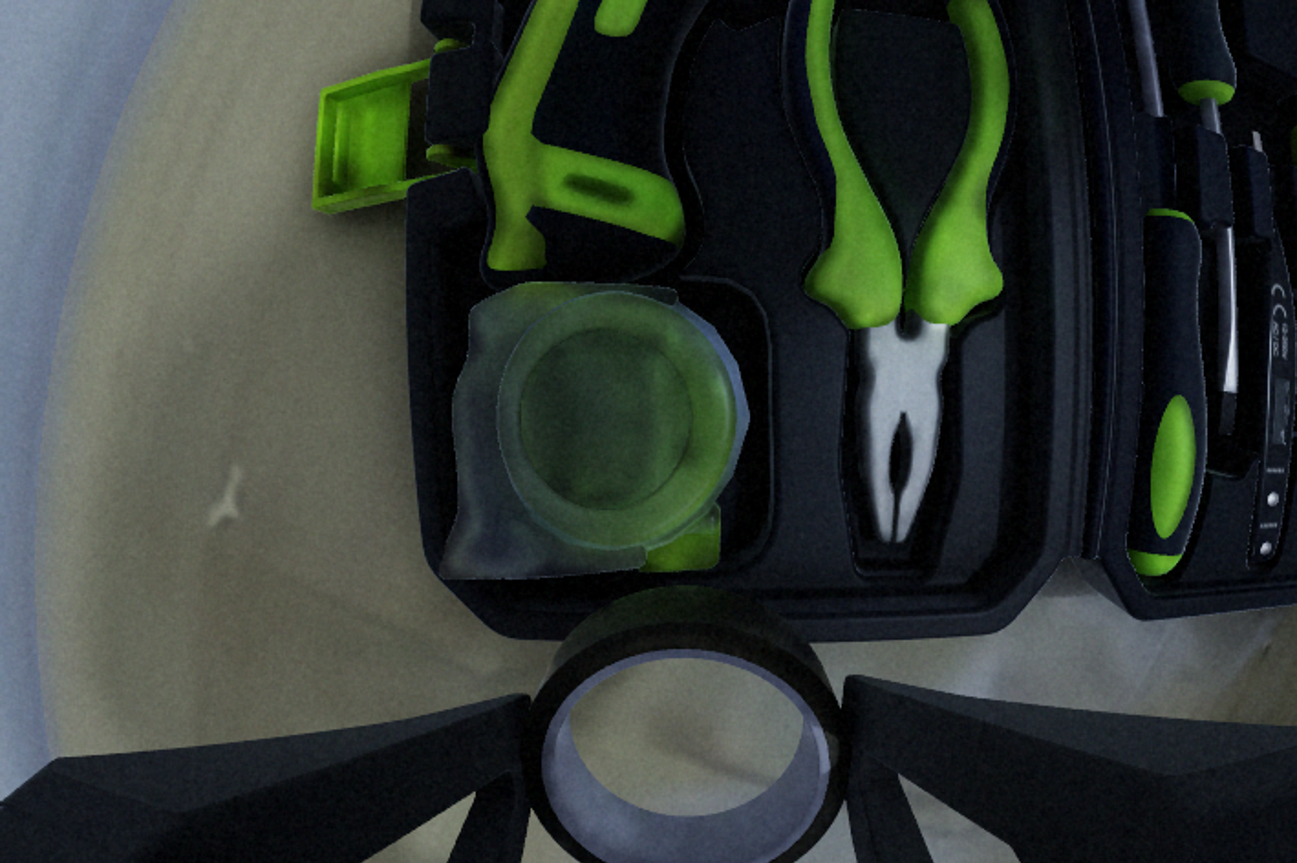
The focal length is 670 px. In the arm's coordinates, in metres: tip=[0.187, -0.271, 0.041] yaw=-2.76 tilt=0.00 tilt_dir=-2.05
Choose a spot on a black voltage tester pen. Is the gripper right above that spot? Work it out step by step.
Black voltage tester pen: at (1275, 368)
Going straight down, the gripper lands at: (690, 627)
Offset right in the picture ≈ 0.161 m
Offset up in the picture ≈ 0.066 m
Picture right, in the arm's axes = (cos(yaw), sin(yaw)) = (cos(-2.76), sin(-2.76)) = (-0.928, -0.372)
Picture up, in the arm's axes = (-sin(yaw), cos(yaw)) = (0.372, -0.928)
Move = offset right × picture right + offset up × picture up = 0.161 × (-0.928, -0.372) + 0.066 × (0.372, -0.928) = (-0.125, -0.121) m
Goal = tip + move = (0.187, -0.271) + (-0.125, -0.121) = (0.062, -0.392) m
Length of the move = √((-0.125)² + (-0.121)²) = 0.174 m
Lined up (within 0.02 m)? 0.174 ≥ 0.02, so no
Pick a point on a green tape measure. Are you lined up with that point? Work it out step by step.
Green tape measure: at (611, 448)
Going straight down, the gripper lands at: (690, 627)
Offset right in the picture ≈ -0.016 m
Offset up in the picture ≈ 0.039 m
Picture right, in the arm's axes = (cos(yaw), sin(yaw)) = (cos(-2.76), sin(-2.76)) = (-0.928, -0.372)
Picture up, in the arm's axes = (-sin(yaw), cos(yaw)) = (0.372, -0.928)
Move = offset right × picture right + offset up × picture up = -0.016 × (-0.928, -0.372) + 0.039 × (0.372, -0.928) = (0.029, -0.030) m
Goal = tip + move = (0.187, -0.271) + (0.029, -0.030) = (0.216, -0.301) m
Length of the move = √(0.029² + (-0.030)²) = 0.042 m
Lined up (within 0.02 m)? 0.042 ≥ 0.02, so no
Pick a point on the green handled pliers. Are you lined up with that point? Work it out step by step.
Green handled pliers: at (851, 284)
Going straight down, the gripper lands at: (690, 627)
Offset right in the picture ≈ 0.035 m
Offset up in the picture ≈ 0.074 m
Picture right, in the arm's axes = (cos(yaw), sin(yaw)) = (cos(-2.76), sin(-2.76)) = (-0.928, -0.372)
Picture up, in the arm's axes = (-sin(yaw), cos(yaw)) = (0.372, -0.928)
Move = offset right × picture right + offset up × picture up = 0.035 × (-0.928, -0.372) + 0.074 × (0.372, -0.928) = (-0.005, -0.082) m
Goal = tip + move = (0.187, -0.271) + (-0.005, -0.082) = (0.182, -0.353) m
Length of the move = √((-0.005)² + (-0.082)²) = 0.082 m
Lined up (within 0.02 m)? 0.082 ≥ 0.02, so no
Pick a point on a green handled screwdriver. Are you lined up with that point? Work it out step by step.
Green handled screwdriver: at (1210, 70)
Going straight down, the gripper lands at: (690, 627)
Offset right in the picture ≈ 0.138 m
Offset up in the picture ≈ 0.147 m
Picture right, in the arm's axes = (cos(yaw), sin(yaw)) = (cos(-2.76), sin(-2.76)) = (-0.928, -0.372)
Picture up, in the arm's axes = (-sin(yaw), cos(yaw)) = (0.372, -0.928)
Move = offset right × picture right + offset up × picture up = 0.138 × (-0.928, -0.372) + 0.147 × (0.372, -0.928) = (-0.073, -0.188) m
Goal = tip + move = (0.187, -0.271) + (-0.073, -0.188) = (0.114, -0.459) m
Length of the move = √((-0.073)² + (-0.188)²) = 0.202 m
Lined up (within 0.02 m)? 0.202 ≥ 0.02, so no
